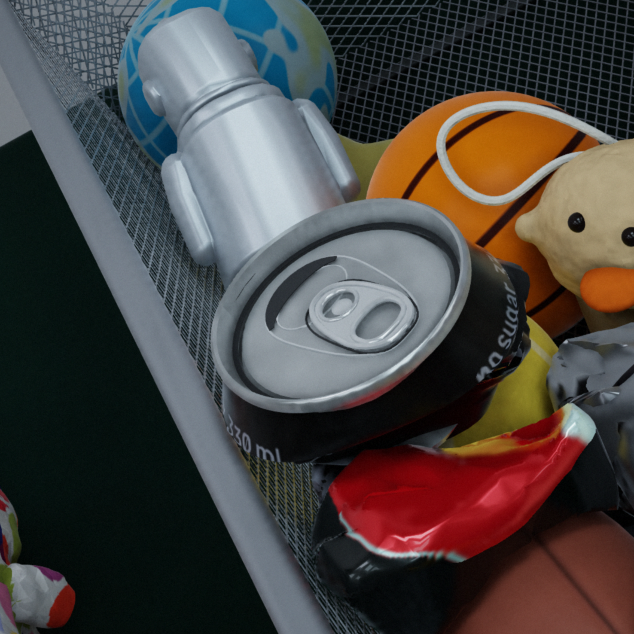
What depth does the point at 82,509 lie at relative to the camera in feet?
1.997

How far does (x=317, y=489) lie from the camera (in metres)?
0.494

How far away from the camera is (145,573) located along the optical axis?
585 millimetres

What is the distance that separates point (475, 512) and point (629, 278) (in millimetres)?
78

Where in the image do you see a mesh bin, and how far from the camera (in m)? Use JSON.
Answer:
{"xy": [225, 475], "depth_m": 0.483}

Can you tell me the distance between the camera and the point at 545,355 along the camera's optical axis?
0.521 meters

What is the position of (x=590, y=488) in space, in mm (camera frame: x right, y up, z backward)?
(53, -33, -475)

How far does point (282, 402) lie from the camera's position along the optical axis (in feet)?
1.510

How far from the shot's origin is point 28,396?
0.646 metres

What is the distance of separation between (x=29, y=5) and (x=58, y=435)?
116 mm

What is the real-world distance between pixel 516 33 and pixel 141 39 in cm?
11.0

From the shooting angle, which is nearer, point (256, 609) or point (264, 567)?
point (264, 567)

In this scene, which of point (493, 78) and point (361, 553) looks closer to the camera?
point (361, 553)

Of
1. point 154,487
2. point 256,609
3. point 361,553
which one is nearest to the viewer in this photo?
point 361,553

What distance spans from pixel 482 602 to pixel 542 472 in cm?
3.0

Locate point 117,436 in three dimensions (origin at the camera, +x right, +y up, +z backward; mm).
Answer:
(-51, -31, -623)

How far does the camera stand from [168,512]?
59.7cm

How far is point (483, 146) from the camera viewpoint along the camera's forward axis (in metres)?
0.550
